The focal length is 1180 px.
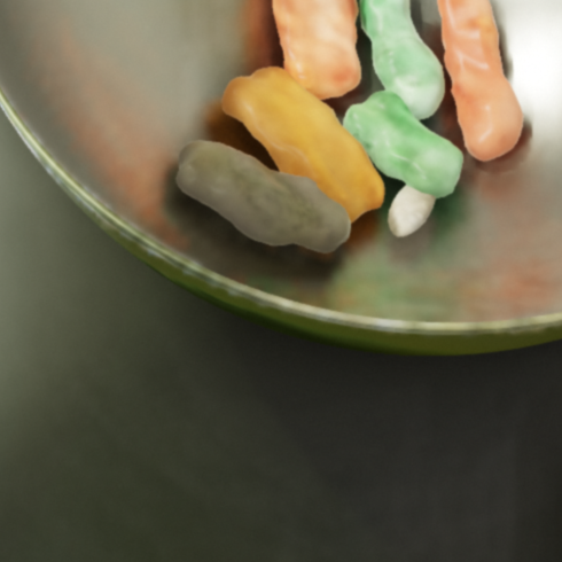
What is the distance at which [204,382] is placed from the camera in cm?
18.5

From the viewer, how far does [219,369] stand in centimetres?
18.6

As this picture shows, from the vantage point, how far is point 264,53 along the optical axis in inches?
7.89

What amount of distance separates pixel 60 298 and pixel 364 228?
0.164 feet

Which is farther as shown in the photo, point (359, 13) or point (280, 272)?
point (359, 13)

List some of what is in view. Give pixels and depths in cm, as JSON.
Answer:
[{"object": "yellow-orange gummy sweet", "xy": [344, 171], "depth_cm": 18.6}, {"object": "orange-pink gummy sweet", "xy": [466, 46], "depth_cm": 19.6}, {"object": "pale green gummy sweet", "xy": [381, 0], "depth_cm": 20.0}, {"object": "grey gummy sweet", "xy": [258, 187], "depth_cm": 17.5}, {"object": "white seed", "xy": [413, 203], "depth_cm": 18.6}, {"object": "peach gummy sweet", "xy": [326, 34], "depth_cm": 19.6}]

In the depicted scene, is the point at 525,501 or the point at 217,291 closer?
the point at 217,291

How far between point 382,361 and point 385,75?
47mm

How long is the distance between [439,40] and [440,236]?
38 mm

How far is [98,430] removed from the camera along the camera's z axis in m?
0.182

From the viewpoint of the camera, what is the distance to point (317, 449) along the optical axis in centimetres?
18.1

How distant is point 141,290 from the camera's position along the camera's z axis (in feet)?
0.624

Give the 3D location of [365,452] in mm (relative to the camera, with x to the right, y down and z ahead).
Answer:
(13, 26, 181)

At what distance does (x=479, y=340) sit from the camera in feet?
0.421

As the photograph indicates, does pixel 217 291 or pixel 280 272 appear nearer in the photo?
pixel 217 291

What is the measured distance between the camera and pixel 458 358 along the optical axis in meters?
0.186

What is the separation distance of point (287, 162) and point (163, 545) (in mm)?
62

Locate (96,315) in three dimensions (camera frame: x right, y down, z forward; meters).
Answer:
(-0.030, 0.006, 0.189)
